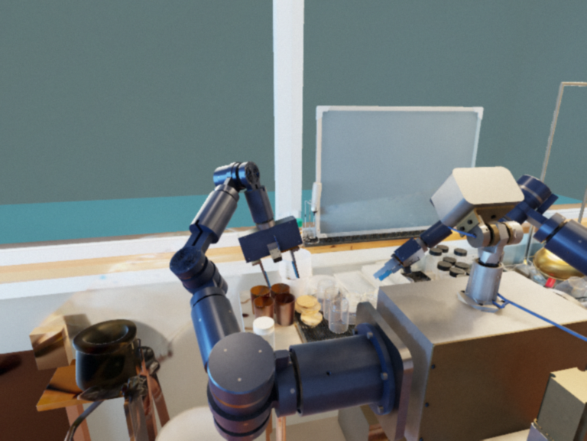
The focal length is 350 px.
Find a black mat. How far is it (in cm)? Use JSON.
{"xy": [369, 238], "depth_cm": 145.1}
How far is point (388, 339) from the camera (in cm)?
51.0
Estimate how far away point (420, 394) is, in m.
0.507
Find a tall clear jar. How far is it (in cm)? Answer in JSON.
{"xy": [334, 315], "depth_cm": 107.6}
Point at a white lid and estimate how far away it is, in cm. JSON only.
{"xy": [267, 328], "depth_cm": 97.5}
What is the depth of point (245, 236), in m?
0.894
